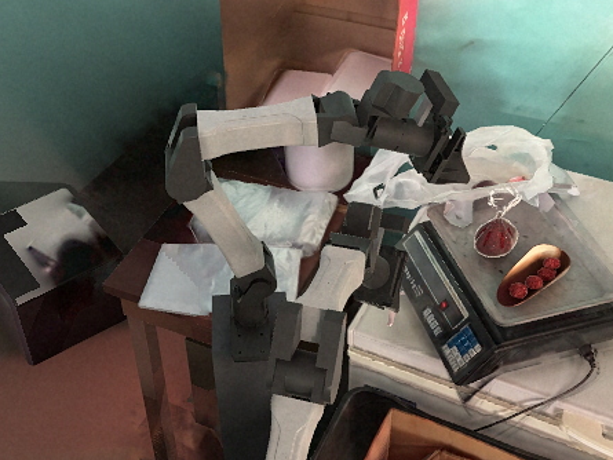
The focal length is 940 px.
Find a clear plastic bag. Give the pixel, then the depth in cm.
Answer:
(489, 240), 164.4 cm

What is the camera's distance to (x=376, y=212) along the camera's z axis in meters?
1.521

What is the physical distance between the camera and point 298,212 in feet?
7.219

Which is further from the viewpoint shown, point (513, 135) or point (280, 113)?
point (513, 135)

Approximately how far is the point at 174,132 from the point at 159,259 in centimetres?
69.0

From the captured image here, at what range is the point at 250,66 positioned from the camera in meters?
2.408

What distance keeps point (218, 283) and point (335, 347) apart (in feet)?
2.755

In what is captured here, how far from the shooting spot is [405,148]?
1.472 m

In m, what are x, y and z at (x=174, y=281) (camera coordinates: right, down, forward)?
(-0.289, 0.113, 2.042)

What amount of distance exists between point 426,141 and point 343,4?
78.7cm

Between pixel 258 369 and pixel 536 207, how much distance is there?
0.597m

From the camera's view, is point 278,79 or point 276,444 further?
point 278,79

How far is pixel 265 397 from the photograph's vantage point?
5.777 ft

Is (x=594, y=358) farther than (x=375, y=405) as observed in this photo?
No

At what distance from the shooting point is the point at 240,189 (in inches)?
89.43

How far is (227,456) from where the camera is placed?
1878mm

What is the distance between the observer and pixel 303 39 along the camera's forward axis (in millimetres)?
2273

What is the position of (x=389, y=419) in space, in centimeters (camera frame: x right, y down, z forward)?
(14.4, 33.1, 165.5)
